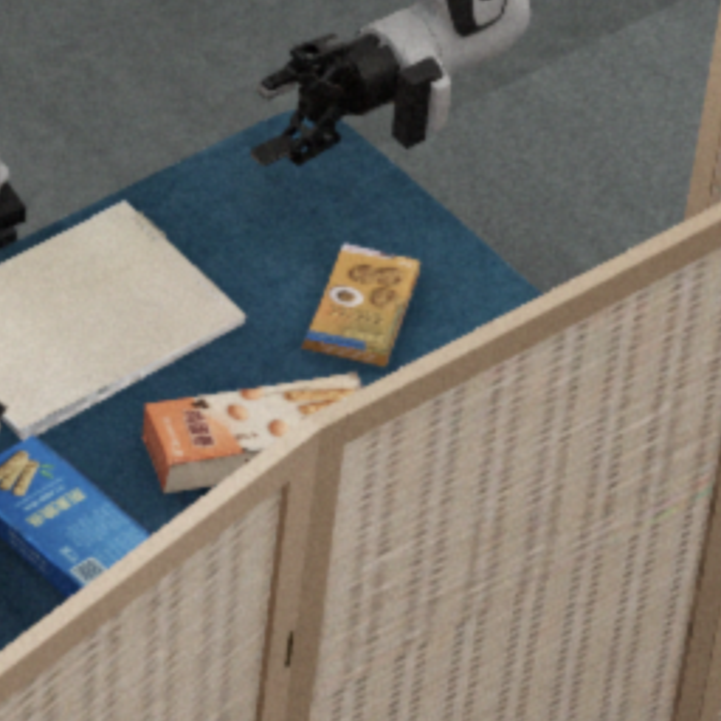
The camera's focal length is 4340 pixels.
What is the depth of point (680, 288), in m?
3.366
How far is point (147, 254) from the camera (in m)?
4.615
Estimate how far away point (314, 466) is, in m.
3.161
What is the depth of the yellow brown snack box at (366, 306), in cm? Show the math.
Actual span ≈ 8.9 cm
Edge pixels: (324, 291), (402, 319)
Span in the image = √((402 - 324)² + (319 - 291)²) = 83 px
Depth = focal length · actual span / span in the image = 4340 · 8.9 / 83 = 465.4 cm
